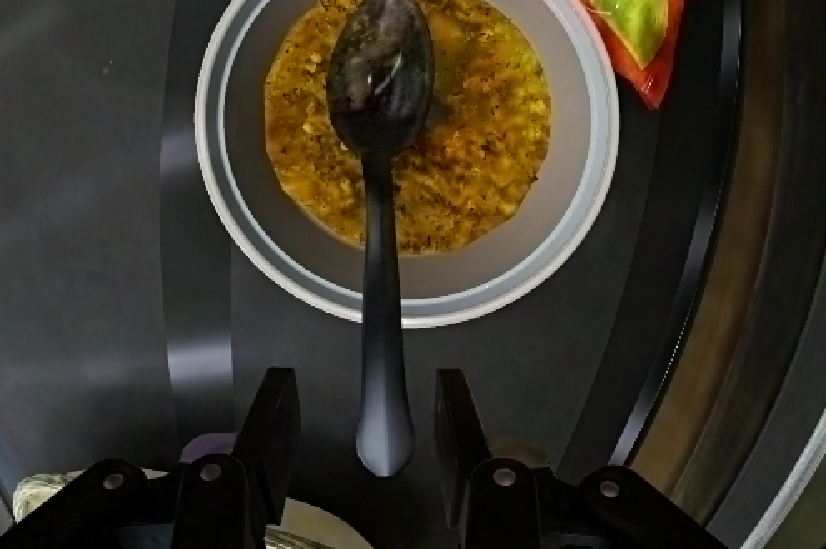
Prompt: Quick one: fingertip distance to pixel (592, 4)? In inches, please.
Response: 5.0 inches.

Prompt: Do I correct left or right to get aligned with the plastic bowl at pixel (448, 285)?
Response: Right.

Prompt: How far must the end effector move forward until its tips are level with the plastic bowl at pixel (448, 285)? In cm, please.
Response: 2.8 centimetres.

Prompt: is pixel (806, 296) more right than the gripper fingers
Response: Yes.

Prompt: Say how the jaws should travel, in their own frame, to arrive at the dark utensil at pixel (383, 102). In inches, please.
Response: Right: 0.2 inches, up: 3.0 inches and forward: 1.6 inches.

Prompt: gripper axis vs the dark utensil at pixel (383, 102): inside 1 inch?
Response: No.

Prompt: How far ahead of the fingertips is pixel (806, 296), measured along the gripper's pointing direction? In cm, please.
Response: 1.9 centimetres.

